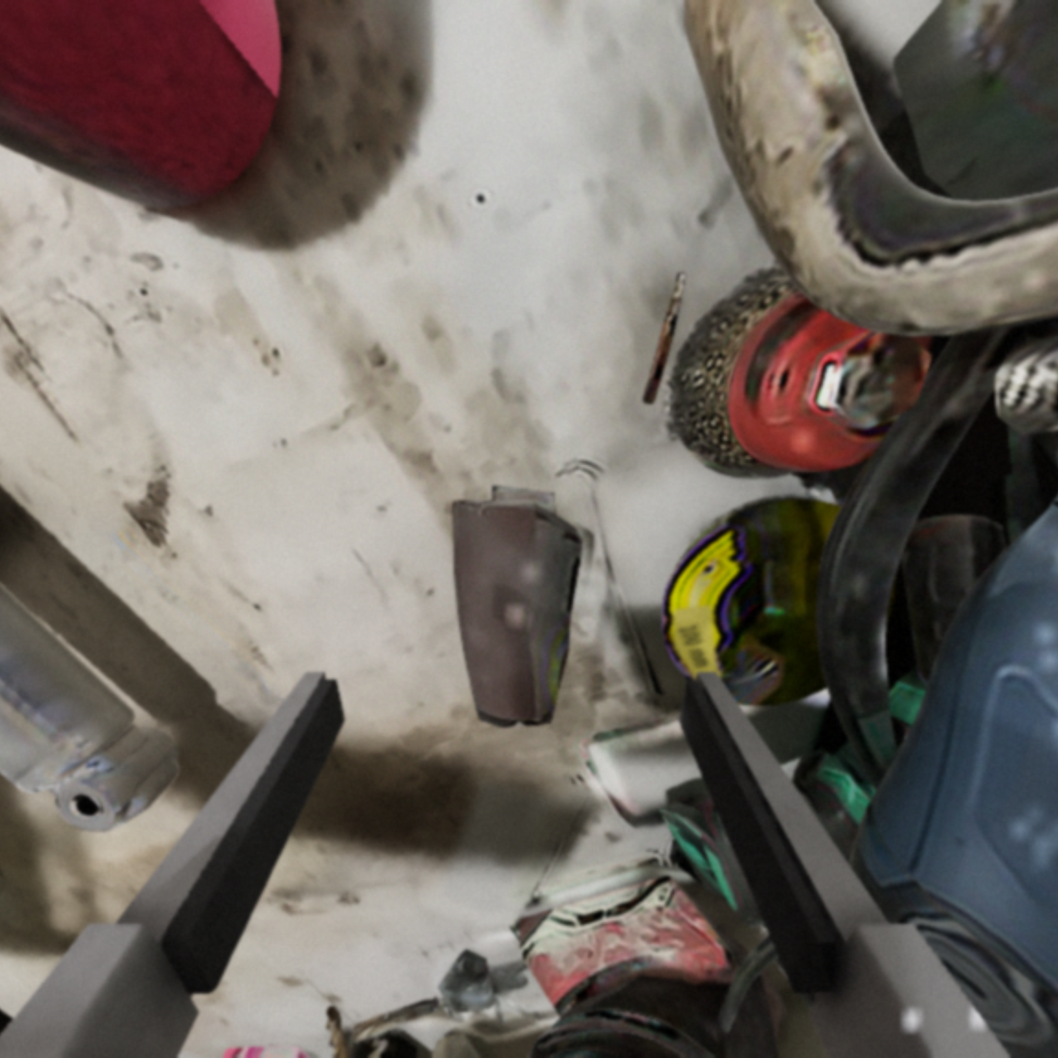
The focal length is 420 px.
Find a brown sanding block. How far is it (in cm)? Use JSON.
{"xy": [506, 636], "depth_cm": 18.2}
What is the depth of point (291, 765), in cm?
7.4
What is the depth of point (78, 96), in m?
0.099
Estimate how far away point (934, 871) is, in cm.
10.5
